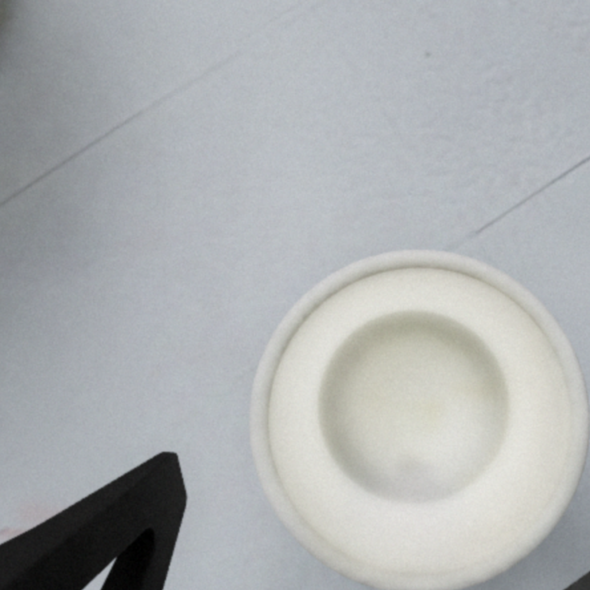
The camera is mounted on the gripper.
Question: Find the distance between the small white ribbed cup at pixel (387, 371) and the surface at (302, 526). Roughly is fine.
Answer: 3 in

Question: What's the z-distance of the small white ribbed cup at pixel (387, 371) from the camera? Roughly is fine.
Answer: 6 in

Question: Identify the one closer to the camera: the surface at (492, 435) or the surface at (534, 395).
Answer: the surface at (534, 395)

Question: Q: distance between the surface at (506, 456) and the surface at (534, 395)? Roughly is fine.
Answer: 1 in

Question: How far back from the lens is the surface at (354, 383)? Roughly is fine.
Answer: 6 in

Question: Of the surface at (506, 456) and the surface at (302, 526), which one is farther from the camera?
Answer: the surface at (506, 456)

